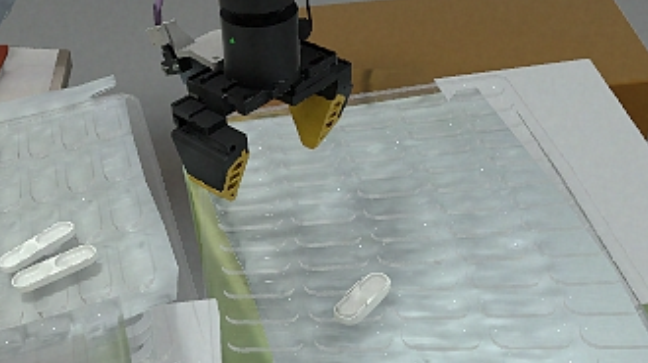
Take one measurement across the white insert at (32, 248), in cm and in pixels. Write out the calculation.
True span: about 6.3 cm
Edges: (0, 268), (72, 225)
Span in pixels = sqrt((72 - 0)^2 + (268 - 225)^2) = 84 px
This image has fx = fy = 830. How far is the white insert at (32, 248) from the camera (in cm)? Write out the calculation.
Distance from the camera = focal length * true span / span in pixels = 830 * 6.3 / 84 = 62.2 cm
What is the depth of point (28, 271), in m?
0.60
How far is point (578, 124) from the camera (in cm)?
98.1
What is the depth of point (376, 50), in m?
1.25
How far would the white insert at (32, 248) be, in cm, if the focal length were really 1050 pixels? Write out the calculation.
Distance from the camera = focal length * true span / span in pixels = 1050 * 6.3 / 84 = 78.8 cm
